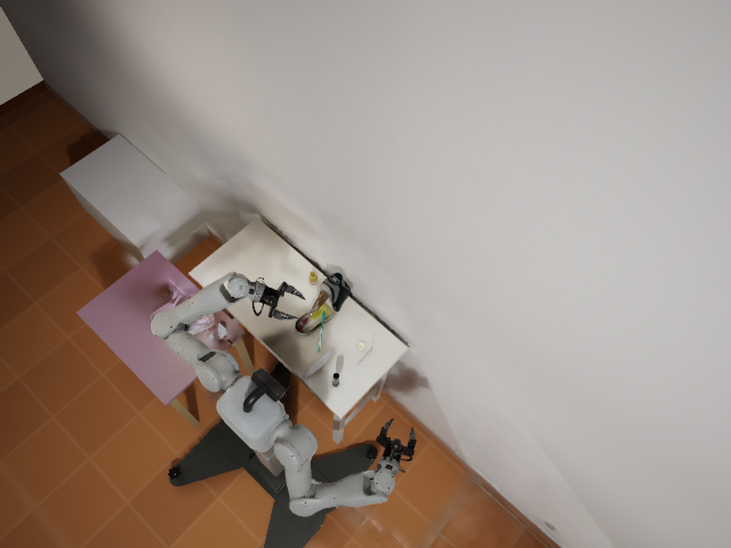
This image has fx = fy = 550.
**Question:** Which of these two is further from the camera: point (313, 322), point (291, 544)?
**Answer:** point (291, 544)

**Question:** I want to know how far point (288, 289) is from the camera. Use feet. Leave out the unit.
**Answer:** 6.9

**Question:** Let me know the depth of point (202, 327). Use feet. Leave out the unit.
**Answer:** 8.6

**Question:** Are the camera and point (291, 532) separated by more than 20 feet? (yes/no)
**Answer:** no

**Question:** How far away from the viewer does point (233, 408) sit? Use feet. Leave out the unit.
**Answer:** 6.1

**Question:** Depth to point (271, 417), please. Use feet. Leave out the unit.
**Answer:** 6.1

